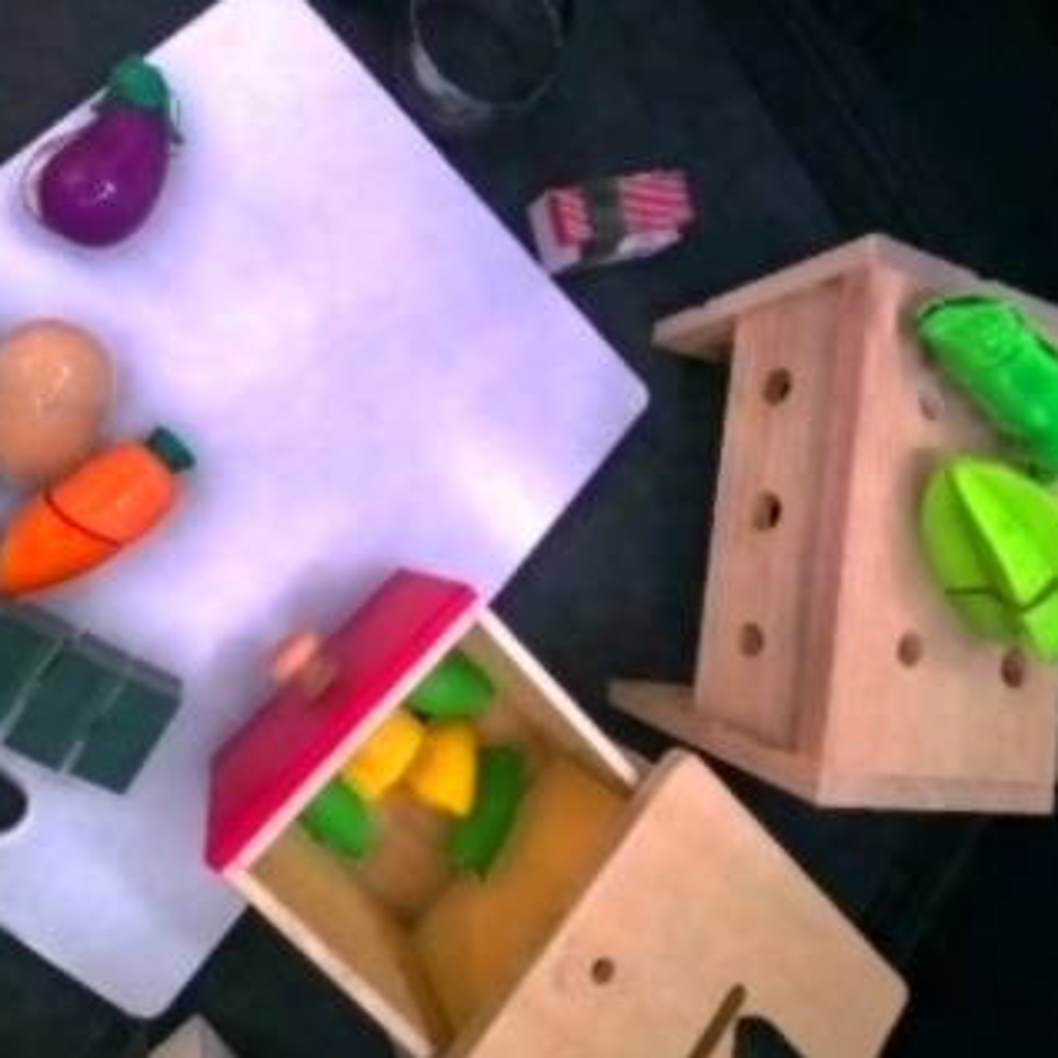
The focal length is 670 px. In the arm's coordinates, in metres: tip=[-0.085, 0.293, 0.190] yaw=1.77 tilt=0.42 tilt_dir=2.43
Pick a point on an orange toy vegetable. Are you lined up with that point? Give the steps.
Orange toy vegetable: at (135, 498)
Spot straight below the gripper: (315, 764)
Offset right in the image ≈ -0.057 m
Offset up in the image ≈ 0.083 m
Image right, in the arm's axes = (cos(yaw), sin(yaw)) = (cos(1.77), sin(1.77)) = (-0.198, 0.980)
Image up, in the arm's axes = (-sin(yaw), cos(yaw)) = (-0.980, -0.198)
Move = offset right × image right + offset up × image up = -0.057 × (-0.198, 0.980) + 0.083 × (-0.980, -0.198) = (-0.070, -0.072) m
New position = tip + move = (-0.085, 0.293) + (-0.070, -0.072) = (-0.155, 0.221) m
Distance to move = √((-0.070)² + (-0.072)²) = 0.100 m
Lined up (within 0.02 m)? 0.100 ≥ 0.02, so no
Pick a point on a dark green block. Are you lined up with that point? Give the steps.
Dark green block: at (65, 729)
Spot straight below the gripper: (315, 764)
Offset right in the image ≈ -0.077 m
Offset up in the image ≈ 0.004 m
Image right, in the arm's axes = (cos(yaw), sin(yaw)) = (cos(1.77), sin(1.77)) = (-0.198, 0.980)
Image up, in the arm's axes = (-sin(yaw), cos(yaw)) = (-0.980, -0.198)
Move = offset right × image right + offset up × image up = -0.077 × (-0.198, 0.980) + 0.004 × (-0.980, -0.198) = (0.011, -0.076) m
New position = tip + move = (-0.085, 0.293) + (0.011, -0.076) = (-0.074, 0.217) m
Distance to move = √(0.011² + (-0.076)²) = 0.077 m
Lined up (within 0.02 m)? 0.077 ≥ 0.02, so no
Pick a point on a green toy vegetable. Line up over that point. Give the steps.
Green toy vegetable: at (999, 372)
Spot straight below the gripper: (315, 764)
Offset right in the image ≈ 0.229 m
Offset up in the image ≈ 0.126 m
Image right, in the arm's axes = (cos(yaw), sin(yaw)) = (cos(1.77), sin(1.77)) = (-0.198, 0.980)
Image up, in the arm's axes = (-sin(yaw), cos(yaw)) = (-0.980, -0.198)
Move = offset right × image right + offset up × image up = 0.229 × (-0.198, 0.980) + 0.126 × (-0.980, -0.198) = (-0.169, 0.199) m
New position = tip + move = (-0.085, 0.293) + (-0.169, 0.199) = (-0.254, 0.492) m
Distance to move = √((-0.169)² + 0.199²) = 0.261 m
Lined up already (within 0.02 m)? 0.261 ≥ 0.02, so no
